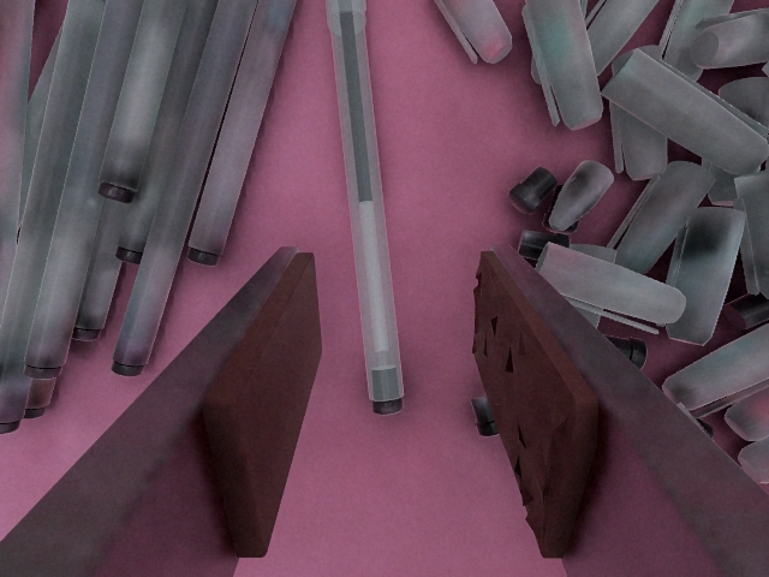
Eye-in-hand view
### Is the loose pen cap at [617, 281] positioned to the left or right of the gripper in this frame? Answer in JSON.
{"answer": "right"}

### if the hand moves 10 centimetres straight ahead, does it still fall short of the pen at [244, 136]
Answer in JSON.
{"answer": false}

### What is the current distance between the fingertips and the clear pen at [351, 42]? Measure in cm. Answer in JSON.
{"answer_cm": 7.6}

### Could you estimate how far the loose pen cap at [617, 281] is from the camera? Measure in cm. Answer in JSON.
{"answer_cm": 9.1}

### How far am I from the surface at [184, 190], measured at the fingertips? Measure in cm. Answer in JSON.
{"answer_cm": 7.8}

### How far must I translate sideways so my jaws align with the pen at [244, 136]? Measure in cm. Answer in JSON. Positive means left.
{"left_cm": 4.2}

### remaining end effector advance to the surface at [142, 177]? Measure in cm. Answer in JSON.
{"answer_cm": 5.1}

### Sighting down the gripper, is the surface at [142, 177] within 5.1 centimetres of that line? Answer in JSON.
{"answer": false}

